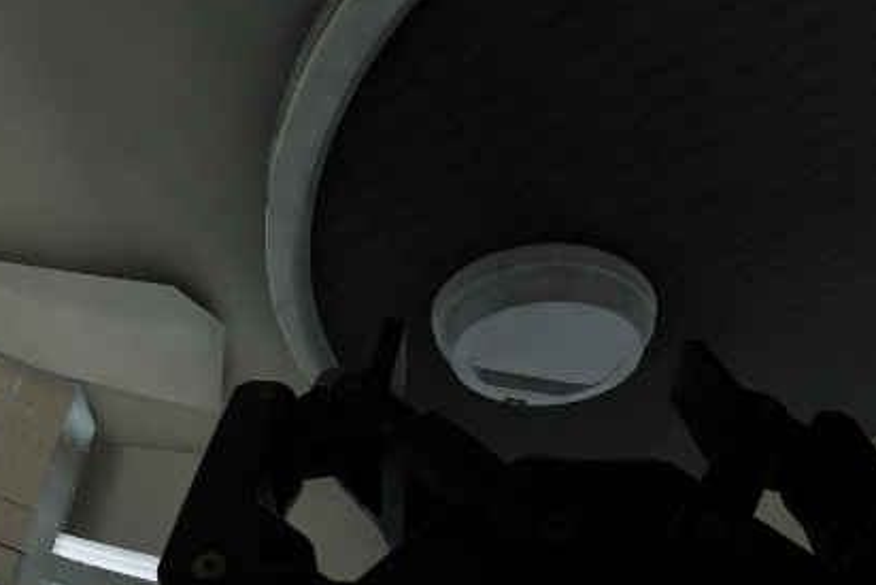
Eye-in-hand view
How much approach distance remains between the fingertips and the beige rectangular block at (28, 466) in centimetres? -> 5.9 centimetres.
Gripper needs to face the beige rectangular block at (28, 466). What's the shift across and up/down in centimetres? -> Left: 33.3 centimetres and down: 13.6 centimetres.
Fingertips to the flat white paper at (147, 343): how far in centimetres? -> 24.2 centimetres.
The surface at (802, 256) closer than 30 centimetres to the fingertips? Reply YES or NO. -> YES.
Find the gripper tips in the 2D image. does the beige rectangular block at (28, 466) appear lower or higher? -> Lower.
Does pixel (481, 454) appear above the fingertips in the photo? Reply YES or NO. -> NO.
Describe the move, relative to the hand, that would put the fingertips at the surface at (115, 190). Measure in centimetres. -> Left: 17.4 centimetres, up: 4.8 centimetres and forward: 4.0 centimetres.
